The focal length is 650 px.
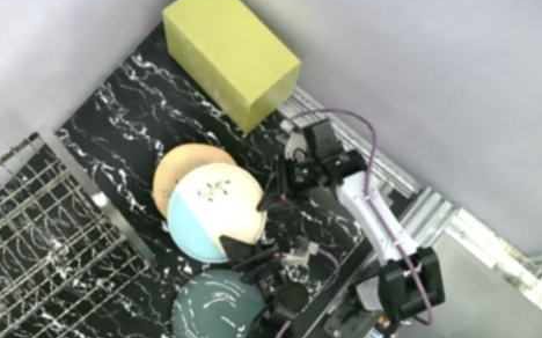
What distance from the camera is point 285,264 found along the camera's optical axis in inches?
52.15

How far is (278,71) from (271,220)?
1.134 ft

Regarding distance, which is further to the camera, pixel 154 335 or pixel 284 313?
pixel 154 335

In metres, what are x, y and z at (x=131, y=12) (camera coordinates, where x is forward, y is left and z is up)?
(1.493, 0.321, 0.360)

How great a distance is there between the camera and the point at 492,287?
4.933ft

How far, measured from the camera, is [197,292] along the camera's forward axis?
56.60 inches

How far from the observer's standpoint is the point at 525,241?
58.84 inches

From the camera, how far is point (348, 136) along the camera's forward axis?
1.593 m

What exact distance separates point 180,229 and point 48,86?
42.0cm

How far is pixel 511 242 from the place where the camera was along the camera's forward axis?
1552 mm

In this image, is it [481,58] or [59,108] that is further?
[59,108]

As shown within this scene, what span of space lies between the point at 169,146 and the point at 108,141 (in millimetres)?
144

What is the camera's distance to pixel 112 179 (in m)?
1.496

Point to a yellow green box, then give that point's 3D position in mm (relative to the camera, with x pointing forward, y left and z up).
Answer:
(227, 32), at (1399, 93, 290)

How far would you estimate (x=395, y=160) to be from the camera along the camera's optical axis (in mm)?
1630

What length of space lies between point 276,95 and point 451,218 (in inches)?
19.54

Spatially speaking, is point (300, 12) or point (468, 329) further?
point (468, 329)

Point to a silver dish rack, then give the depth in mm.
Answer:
(110,210), 1087 mm

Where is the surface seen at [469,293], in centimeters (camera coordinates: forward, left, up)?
(149.6, -44.7, -28.2)
